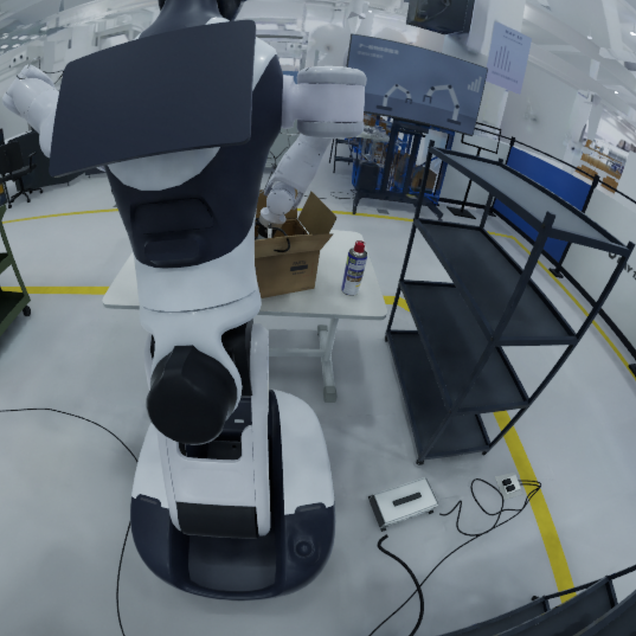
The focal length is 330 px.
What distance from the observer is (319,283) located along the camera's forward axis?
3.861 feet

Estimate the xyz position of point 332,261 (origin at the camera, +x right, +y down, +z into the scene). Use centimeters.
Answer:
(5.6, -22.7, 130.0)

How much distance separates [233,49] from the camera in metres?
0.280

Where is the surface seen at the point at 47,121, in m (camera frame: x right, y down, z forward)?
(-0.494, -0.356, 0.378)

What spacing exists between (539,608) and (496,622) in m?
0.204

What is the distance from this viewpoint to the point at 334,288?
3.828 ft

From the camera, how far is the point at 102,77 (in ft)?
0.890

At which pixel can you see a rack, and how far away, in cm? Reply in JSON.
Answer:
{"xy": [503, 300], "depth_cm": 97.3}

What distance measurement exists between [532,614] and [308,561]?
37.63 inches

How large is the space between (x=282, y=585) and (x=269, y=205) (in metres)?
1.017

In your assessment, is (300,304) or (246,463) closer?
(246,463)

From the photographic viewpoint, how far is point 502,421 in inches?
58.14

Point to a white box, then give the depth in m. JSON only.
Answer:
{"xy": [405, 500], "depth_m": 1.072}

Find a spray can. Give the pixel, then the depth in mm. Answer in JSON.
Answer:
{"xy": [355, 276], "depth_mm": 1085}

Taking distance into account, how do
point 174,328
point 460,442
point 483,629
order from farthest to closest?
point 460,442 → point 483,629 → point 174,328

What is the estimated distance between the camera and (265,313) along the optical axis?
1041mm

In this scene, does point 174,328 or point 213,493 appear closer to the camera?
point 174,328

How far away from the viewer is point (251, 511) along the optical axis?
622 millimetres

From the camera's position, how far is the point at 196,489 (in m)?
0.601

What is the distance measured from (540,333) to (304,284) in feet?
2.605
